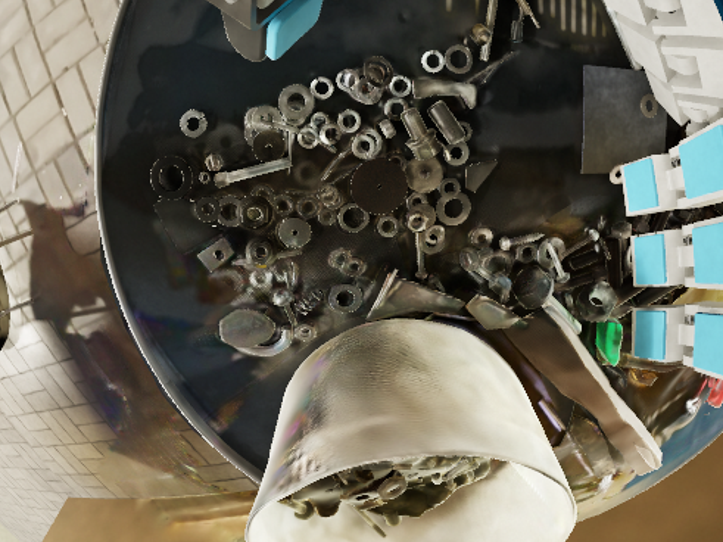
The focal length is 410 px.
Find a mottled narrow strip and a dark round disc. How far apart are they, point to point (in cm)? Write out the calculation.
Mottled narrow strip: pixel (595, 449), depth ≈ 22.2 cm
Dark round disc: pixel (390, 171), depth ≈ 18.6 cm
Difference across the image ≈ 24.0 cm
Depth difference = 22.2 − 18.6 = 3.6 cm
Straight-line distance = √(difference across the image² + depth difference²) = √(24.0² + 3.6²) = 24.3 cm
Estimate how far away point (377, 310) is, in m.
0.20
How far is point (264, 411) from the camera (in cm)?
22.7
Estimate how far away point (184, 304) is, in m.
0.20
